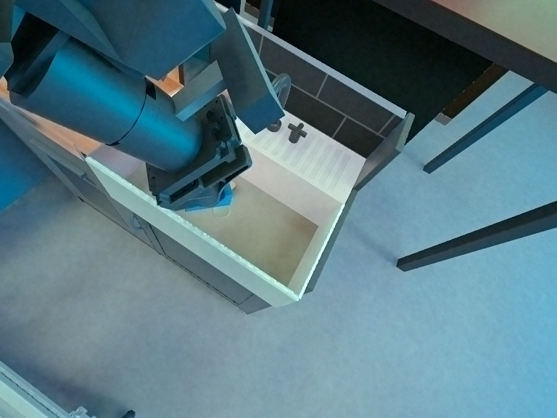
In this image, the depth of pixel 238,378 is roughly 68.4 cm.
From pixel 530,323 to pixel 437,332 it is 46.4 cm.
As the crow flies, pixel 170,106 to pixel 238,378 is 76.7 cm.
